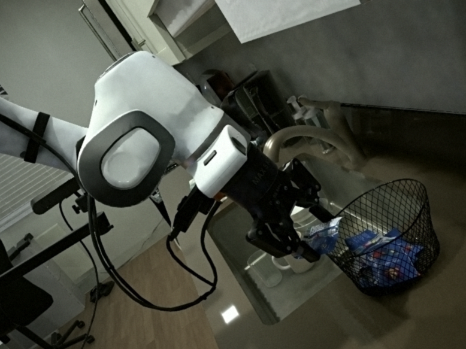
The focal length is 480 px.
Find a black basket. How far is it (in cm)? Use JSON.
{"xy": [425, 270], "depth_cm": 75.0}
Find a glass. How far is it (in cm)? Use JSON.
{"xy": [261, 269], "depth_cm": 137.7}
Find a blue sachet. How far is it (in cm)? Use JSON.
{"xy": [326, 241], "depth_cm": 64.9}
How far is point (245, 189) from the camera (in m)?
0.594
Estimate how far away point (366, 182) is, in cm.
121.2
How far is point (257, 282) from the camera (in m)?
1.485
